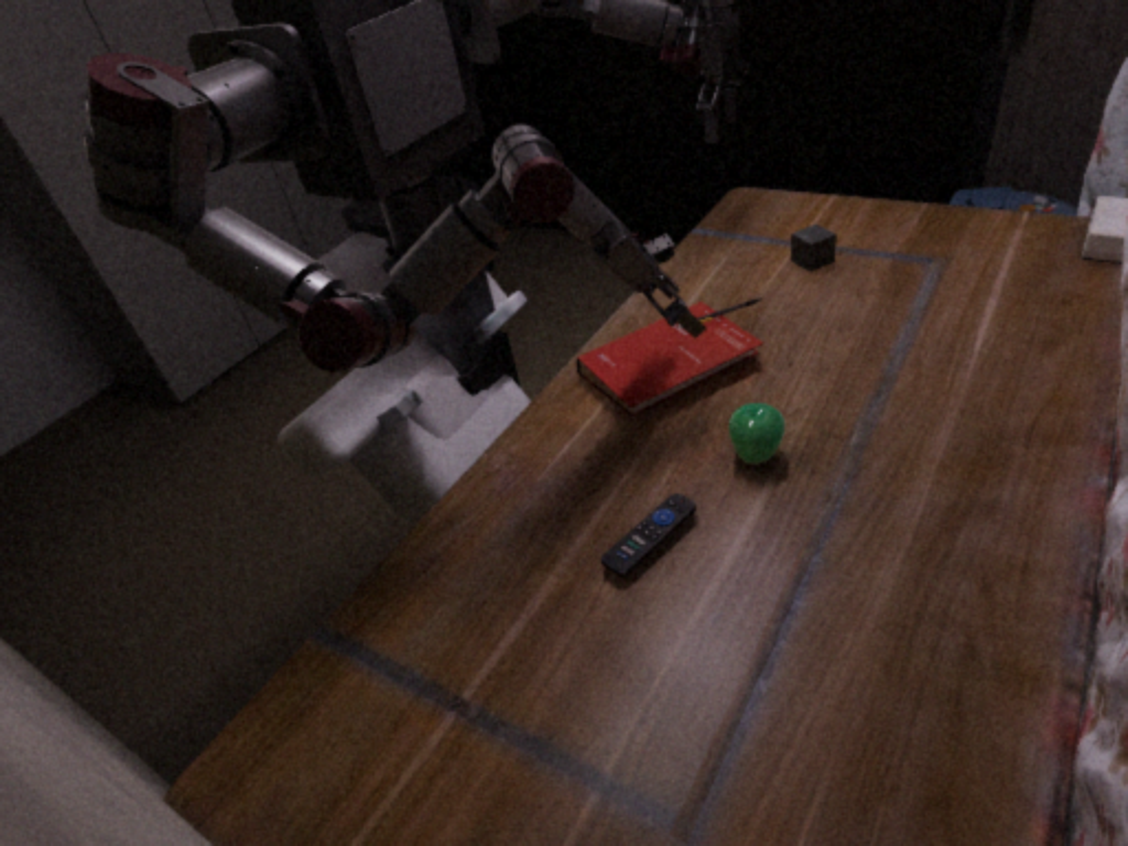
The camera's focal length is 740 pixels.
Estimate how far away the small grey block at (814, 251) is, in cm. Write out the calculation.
Actual span ≈ 8.3 cm
Edges: (814, 224), (814, 270)
Span in the image = 270 - 224 = 46 px
Depth = focal length * actual span / span in the image = 740 * 8.3 / 46 = 133.5 cm
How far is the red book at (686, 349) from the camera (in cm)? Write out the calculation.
Actual span ≈ 24.1 cm
Edges: (598, 389), (738, 326)
Span in the image = sqrt((738 - 598)^2 + (389 - 326)^2) = 154 px
Depth = focal length * actual span / span in the image = 740 * 24.1 / 154 = 115.8 cm
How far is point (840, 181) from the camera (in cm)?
271.2
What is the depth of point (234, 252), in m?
0.798
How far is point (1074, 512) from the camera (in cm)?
83.8
